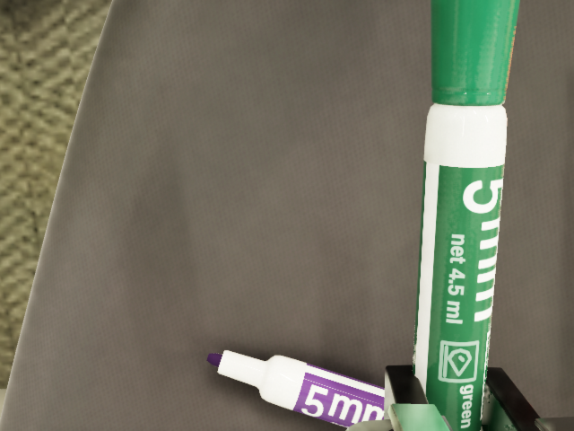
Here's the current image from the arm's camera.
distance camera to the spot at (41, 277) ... 26 cm
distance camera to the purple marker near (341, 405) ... 23 cm
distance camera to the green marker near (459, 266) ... 14 cm
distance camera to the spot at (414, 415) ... 12 cm
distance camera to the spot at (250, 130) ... 23 cm
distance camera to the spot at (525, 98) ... 22 cm
